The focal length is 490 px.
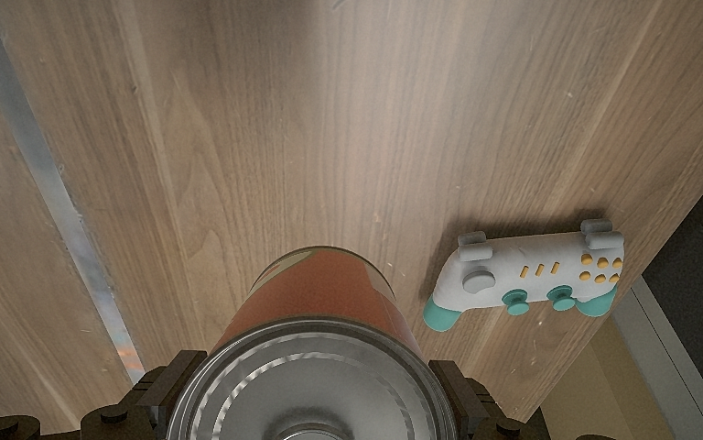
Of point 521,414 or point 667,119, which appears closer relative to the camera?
point 667,119

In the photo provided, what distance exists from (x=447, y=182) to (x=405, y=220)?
45mm

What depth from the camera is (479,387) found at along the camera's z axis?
0.448 feet

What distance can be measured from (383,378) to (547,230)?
1.035 ft

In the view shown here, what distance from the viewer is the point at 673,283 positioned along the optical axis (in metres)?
0.713

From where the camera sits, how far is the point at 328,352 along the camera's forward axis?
11.1 centimetres

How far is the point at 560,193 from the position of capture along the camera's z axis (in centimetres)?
36.3

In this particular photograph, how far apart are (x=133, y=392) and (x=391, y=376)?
0.064 metres

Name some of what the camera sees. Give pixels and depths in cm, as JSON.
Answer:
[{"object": "white gaming controller", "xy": [516, 273], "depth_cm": 36.0}]

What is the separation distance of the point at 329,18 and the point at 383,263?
0.680ft

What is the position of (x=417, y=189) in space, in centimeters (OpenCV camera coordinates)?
(4.8, -2.2, 35.4)

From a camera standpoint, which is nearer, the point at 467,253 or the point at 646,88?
the point at 646,88

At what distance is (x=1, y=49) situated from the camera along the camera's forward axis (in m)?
0.272

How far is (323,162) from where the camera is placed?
335 mm

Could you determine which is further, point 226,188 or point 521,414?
point 521,414

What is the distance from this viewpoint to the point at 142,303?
1.428ft

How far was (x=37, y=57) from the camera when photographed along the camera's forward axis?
27.6 cm

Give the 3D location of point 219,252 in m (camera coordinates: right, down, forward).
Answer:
(-0.105, 0.026, 0.393)
